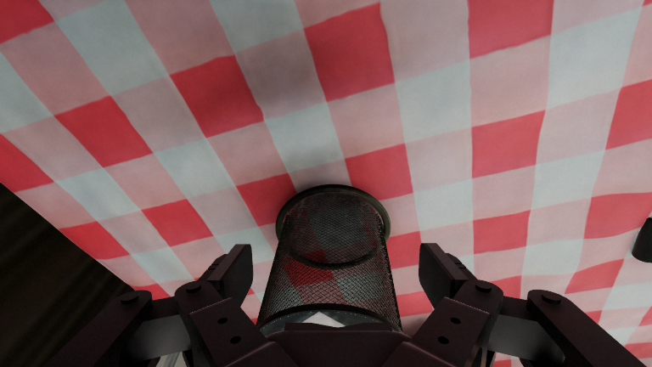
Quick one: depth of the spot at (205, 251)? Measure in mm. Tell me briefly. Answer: 243 millimetres or so.
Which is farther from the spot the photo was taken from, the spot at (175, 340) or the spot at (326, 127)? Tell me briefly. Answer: Looks like the spot at (326, 127).
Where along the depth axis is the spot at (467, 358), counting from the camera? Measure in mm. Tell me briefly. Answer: 62 millimetres, roughly.
